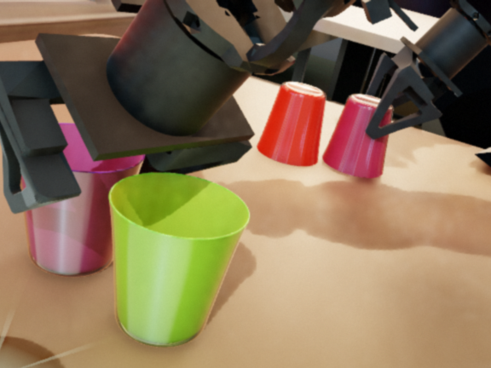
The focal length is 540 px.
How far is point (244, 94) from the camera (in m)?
0.863
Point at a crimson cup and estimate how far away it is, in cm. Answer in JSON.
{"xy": [342, 152], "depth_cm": 62.8}
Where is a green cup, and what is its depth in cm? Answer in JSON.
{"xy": [180, 250], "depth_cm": 26.7}
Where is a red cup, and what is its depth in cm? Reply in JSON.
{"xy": [298, 103], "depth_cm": 60.2}
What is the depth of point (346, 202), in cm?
56.5
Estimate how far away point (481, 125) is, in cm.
100.1
